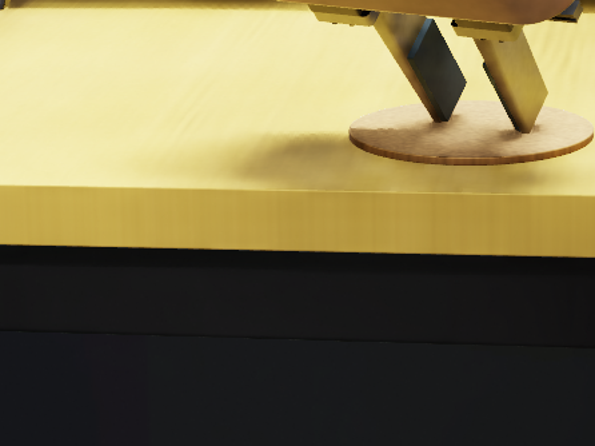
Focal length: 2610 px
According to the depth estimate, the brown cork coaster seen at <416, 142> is 106 cm from the camera.
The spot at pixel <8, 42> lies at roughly 129 cm from the camera.
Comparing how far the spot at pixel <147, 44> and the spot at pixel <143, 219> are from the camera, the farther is the spot at pixel <147, 44>.
